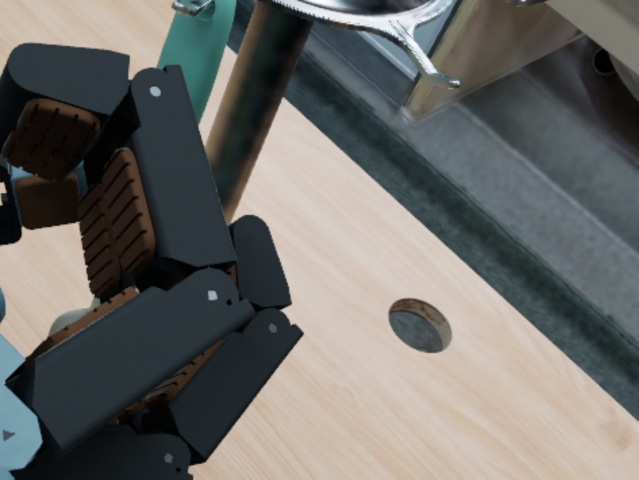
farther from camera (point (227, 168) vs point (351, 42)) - Point (351, 42).
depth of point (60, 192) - 0.310 m.
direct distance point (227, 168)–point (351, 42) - 1.747 m.
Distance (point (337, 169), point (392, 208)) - 0.055 m.
